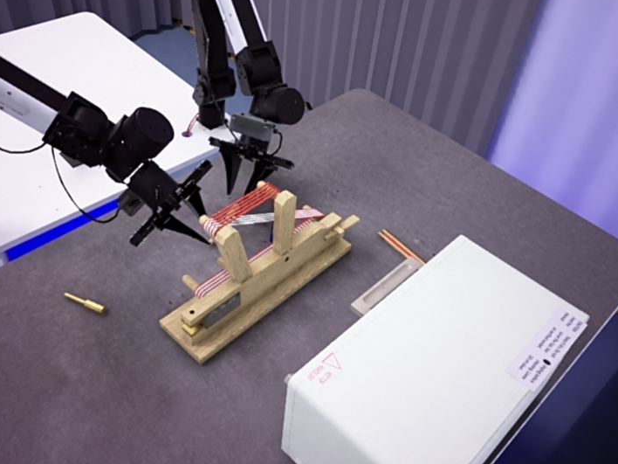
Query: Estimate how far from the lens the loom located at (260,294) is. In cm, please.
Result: roughly 99.0 cm
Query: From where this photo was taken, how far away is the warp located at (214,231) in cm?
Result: roughly 85.3 cm
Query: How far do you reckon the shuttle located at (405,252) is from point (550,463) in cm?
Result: roughly 94.2 cm
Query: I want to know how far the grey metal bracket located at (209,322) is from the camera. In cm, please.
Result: roughly 90.3 cm
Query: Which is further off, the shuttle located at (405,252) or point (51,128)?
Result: the shuttle located at (405,252)
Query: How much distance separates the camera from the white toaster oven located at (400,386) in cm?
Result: roughly 68.1 cm
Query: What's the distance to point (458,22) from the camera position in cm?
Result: roughly 199.7 cm
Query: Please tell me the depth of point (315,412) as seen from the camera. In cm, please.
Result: roughly 66.4 cm
